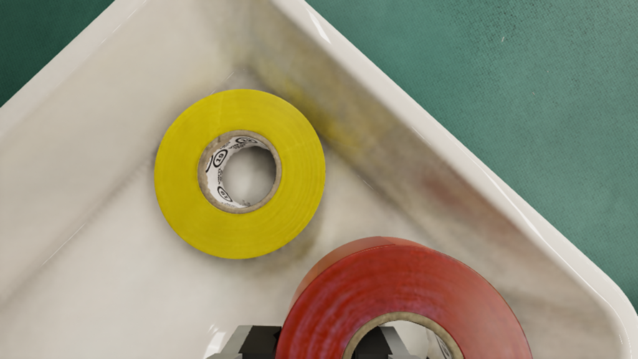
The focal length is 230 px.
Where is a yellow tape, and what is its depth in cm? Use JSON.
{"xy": [192, 153], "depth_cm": 10.0}
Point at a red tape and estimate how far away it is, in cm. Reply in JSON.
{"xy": [461, 313], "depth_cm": 6.7}
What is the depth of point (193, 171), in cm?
10.0
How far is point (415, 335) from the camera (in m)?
0.113
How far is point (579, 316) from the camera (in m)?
0.082
